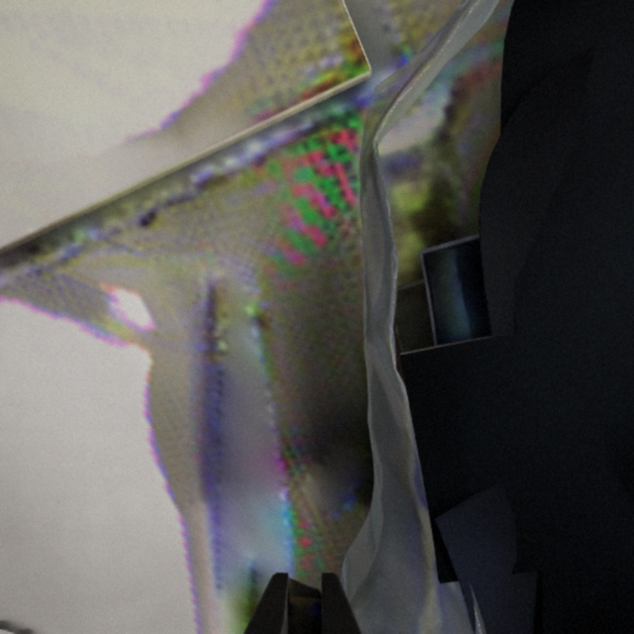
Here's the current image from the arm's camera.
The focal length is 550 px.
The camera is separated from the point at x=279, y=550 by one hundred fifty-three millimetres.
The camera is separated from the point at x=360, y=433 by one hundred forty-two millimetres.
The camera is separated from the point at x=150, y=122 by one hundred twelve millimetres.
The camera is separated from the point at x=568, y=39 by eighty-five millimetres.
